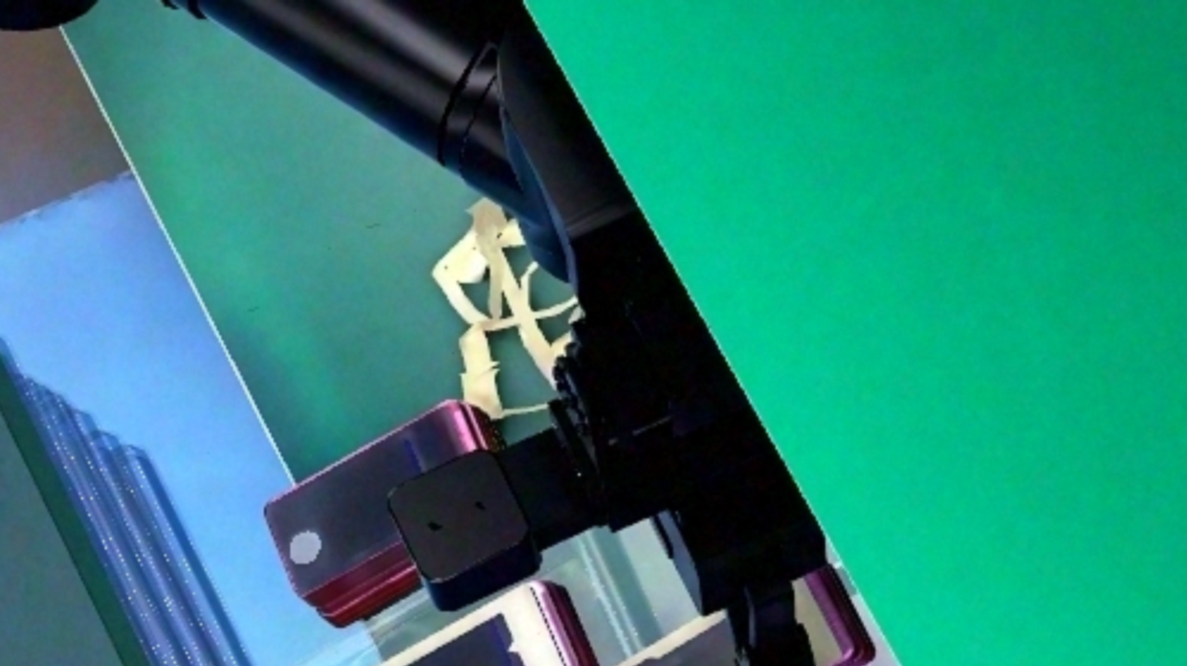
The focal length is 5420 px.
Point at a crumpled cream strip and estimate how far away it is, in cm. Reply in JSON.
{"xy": [493, 220], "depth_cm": 245.9}
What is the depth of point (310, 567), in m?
2.39
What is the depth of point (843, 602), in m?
2.27
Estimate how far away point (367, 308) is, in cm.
247.4
